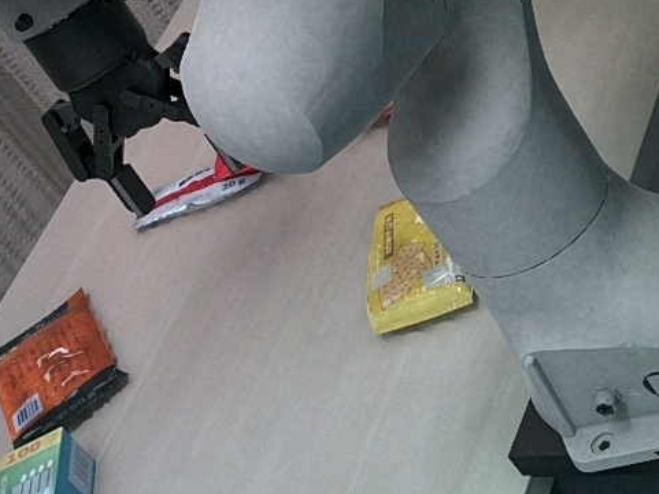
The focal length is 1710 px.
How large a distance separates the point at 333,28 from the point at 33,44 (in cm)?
38.8

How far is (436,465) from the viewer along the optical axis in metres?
1.169

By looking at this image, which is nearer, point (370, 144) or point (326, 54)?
point (326, 54)

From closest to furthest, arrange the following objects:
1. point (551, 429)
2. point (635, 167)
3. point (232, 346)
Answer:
point (551, 429)
point (635, 167)
point (232, 346)

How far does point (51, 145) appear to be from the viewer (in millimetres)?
2615

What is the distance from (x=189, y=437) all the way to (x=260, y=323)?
117 millimetres

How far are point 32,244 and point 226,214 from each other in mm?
1100

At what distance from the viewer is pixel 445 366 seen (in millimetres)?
1238

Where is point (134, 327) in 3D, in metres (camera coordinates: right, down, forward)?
(-0.173, 0.072, 1.517)

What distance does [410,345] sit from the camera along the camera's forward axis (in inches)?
50.32

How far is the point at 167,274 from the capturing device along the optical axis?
5.085 ft

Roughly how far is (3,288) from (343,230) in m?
1.241

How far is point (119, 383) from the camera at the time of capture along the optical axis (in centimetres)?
146.6

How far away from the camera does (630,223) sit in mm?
1020

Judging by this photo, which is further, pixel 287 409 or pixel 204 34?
pixel 287 409

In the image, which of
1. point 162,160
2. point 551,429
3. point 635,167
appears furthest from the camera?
point 162,160

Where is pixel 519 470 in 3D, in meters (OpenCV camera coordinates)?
(0.124, 0.145, 1.112)

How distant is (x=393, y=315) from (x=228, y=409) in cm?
16.3

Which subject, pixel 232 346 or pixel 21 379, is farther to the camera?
pixel 21 379

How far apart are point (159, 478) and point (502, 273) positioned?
43.8 centimetres

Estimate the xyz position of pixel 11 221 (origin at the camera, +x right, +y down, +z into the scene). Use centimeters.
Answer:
(-48.0, -3.9, 257.9)

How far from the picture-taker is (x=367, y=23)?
2.833 feet

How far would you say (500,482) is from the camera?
1.123 meters
